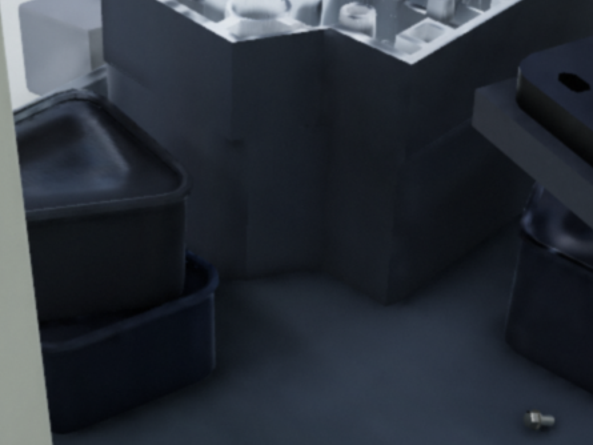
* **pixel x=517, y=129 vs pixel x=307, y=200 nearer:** pixel x=517, y=129
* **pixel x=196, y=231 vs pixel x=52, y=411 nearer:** pixel x=52, y=411
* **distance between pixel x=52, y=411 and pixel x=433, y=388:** 9.1 inches
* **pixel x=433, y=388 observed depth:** 36.3 inches
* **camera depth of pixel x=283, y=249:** 39.2 inches
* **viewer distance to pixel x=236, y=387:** 36.2 inches
